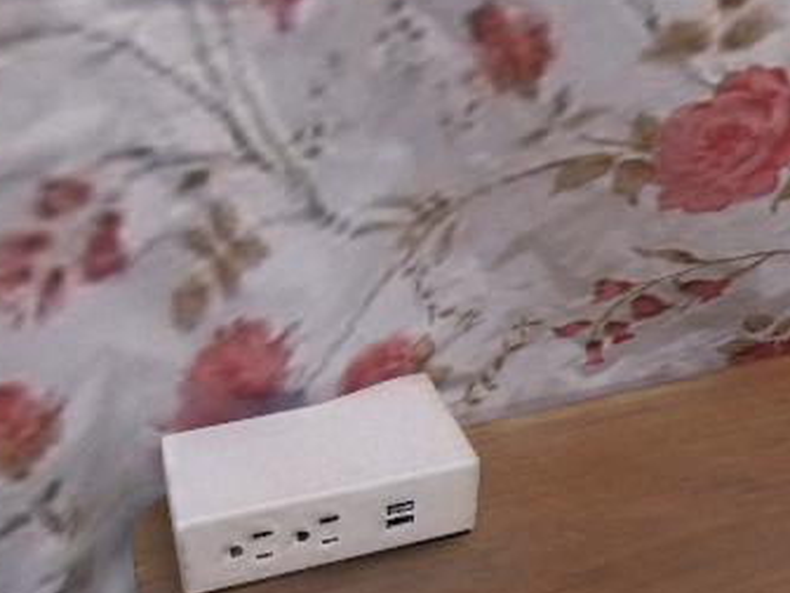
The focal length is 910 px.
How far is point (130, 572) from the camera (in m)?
0.469
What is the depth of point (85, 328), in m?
0.364
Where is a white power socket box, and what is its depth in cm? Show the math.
Pixel: (384, 483)
Edges: (171, 518), (470, 447)
Size in the image = sqrt((470 - 171)^2 + (518 - 447)^2) = 307 px
Physical size ≈ 13.8 cm
Depth = focal length * physical size / size in the image = 910 * 13.8 / 307 = 40.9 cm
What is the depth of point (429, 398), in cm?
45.4
